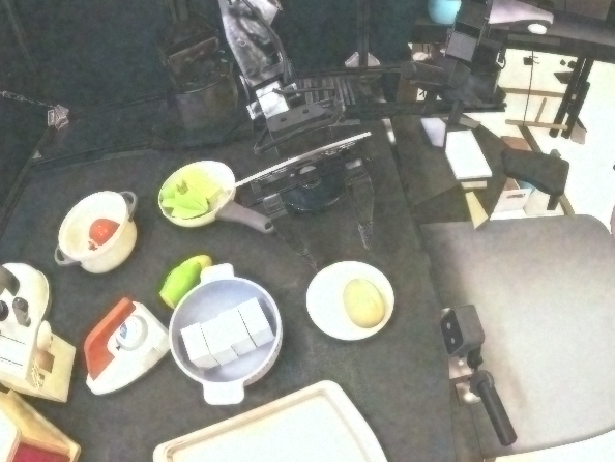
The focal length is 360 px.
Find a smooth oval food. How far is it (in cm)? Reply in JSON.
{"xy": [365, 304], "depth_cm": 36.4}
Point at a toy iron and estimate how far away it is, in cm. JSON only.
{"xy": [121, 341], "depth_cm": 33.8}
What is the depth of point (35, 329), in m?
0.270
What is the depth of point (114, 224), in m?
0.437
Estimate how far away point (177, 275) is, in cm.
38.7
